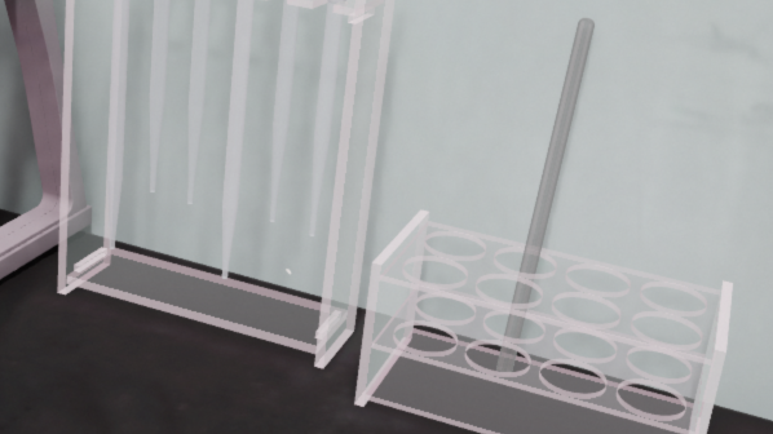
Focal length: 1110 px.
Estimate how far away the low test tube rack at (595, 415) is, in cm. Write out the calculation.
Real span ≈ 15.6 cm
Edges: (365, 309), (716, 394)
Span in the image = √((716 − 365)² + (394 − 309)²) = 361 px
Depth = focal length × real span ÷ span in the image = 1110 × 15.6 ÷ 361 = 48.0 cm
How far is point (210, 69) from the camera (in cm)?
61.6
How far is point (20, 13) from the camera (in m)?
0.59
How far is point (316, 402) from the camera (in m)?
0.52
